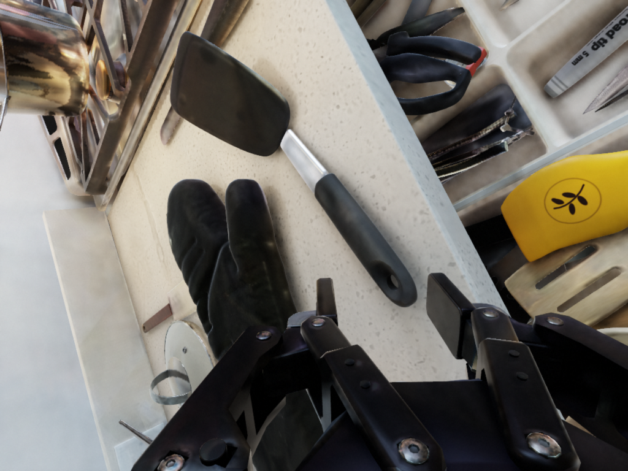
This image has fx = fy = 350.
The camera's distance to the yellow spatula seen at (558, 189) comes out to 10.4 inches.
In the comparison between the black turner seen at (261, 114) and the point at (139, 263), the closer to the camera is the black turner seen at (261, 114).
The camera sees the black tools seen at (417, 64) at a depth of 12.7 inches.
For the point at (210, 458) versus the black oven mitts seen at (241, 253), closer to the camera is the point at (210, 458).
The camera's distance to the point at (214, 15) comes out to 13.6 inches.
